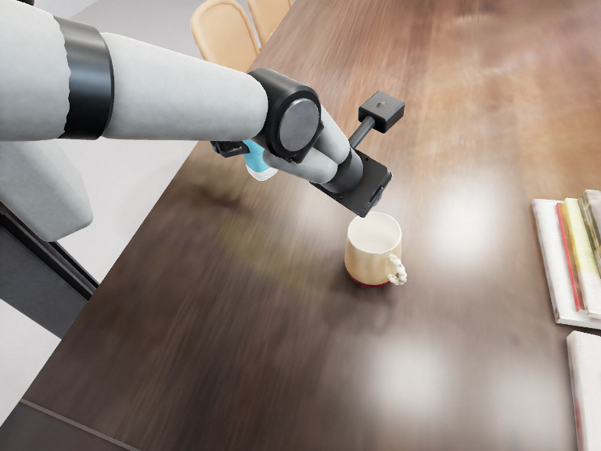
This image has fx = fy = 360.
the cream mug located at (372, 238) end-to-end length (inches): 4.6
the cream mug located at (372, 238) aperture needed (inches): 3.3
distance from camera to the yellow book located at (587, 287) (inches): 20.4
